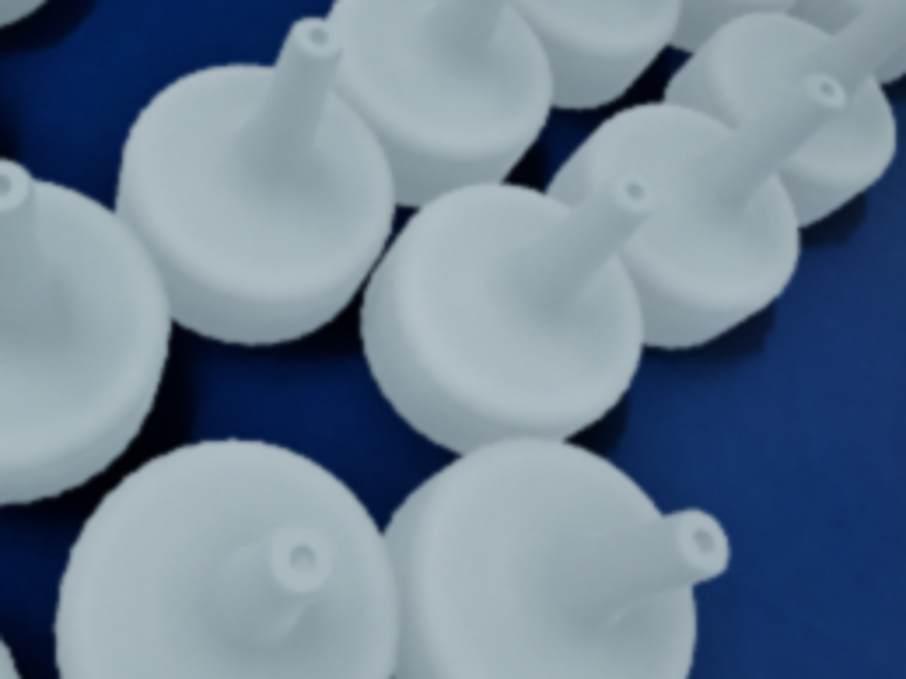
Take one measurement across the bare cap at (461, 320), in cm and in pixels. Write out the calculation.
Real size ≈ 3.4 cm
Edges: (360, 330), (639, 304)
Apparent size = √((639 - 360)² + (330 - 304)²) = 280 px
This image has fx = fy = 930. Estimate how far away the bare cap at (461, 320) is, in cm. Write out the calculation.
Distance = focal length · real size / apparent size = 930 · 3.4 / 280 = 11.3 cm
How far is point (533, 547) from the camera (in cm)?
9.4
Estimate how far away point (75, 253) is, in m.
0.097
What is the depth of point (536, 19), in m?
0.133
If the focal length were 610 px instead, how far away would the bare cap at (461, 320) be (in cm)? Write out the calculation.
Distance = focal length · real size / apparent size = 610 · 3.4 / 280 = 7.4 cm
